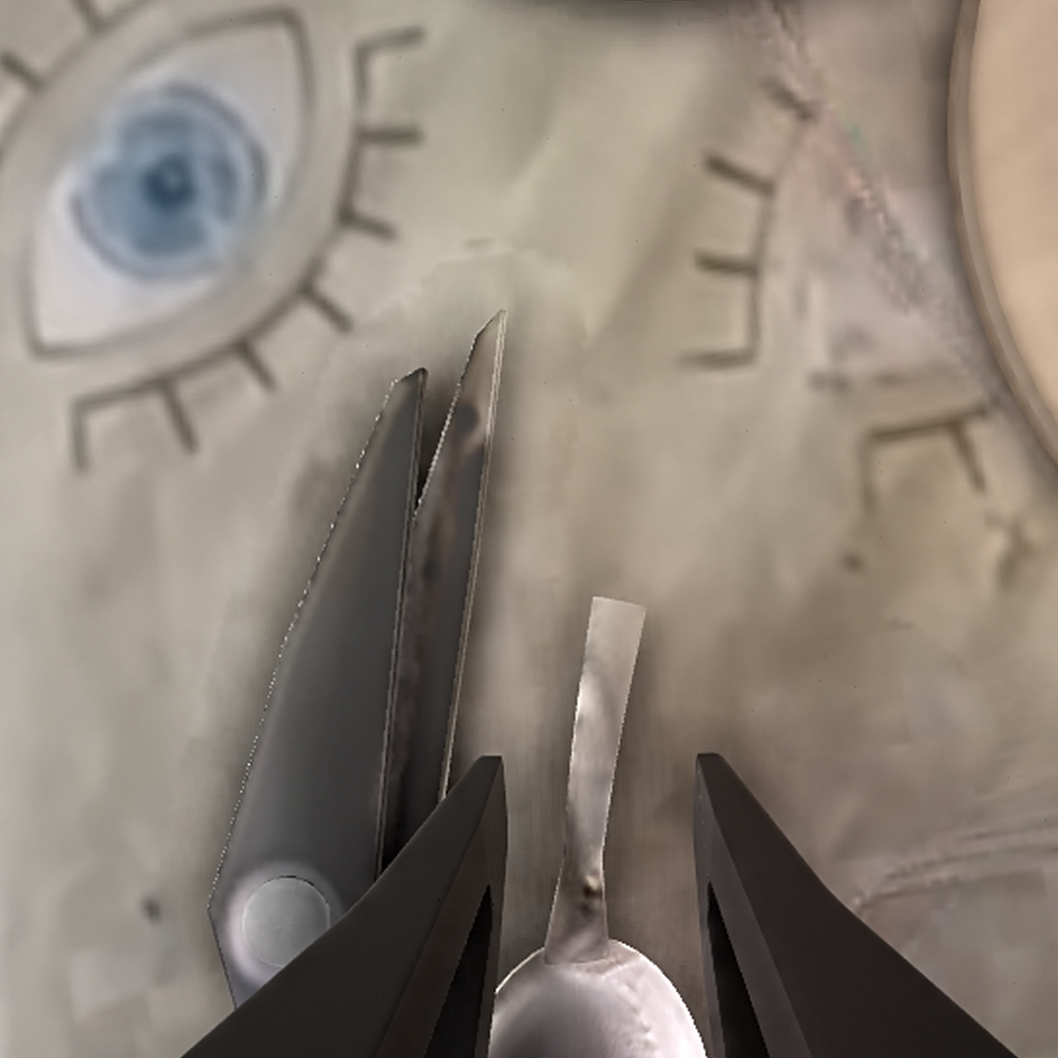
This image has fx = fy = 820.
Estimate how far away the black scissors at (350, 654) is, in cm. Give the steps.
Actual size ≈ 2.5 cm
Edges: (287, 636), (458, 685)
Apparent size = √((458 - 287)² + (685 - 636)²) = 178 px
Depth = focal length × actual size / apparent size = 820 × 2.5 / 178 = 11.5 cm
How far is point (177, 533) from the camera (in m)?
0.12
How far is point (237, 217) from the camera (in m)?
0.12
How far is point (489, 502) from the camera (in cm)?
12.1
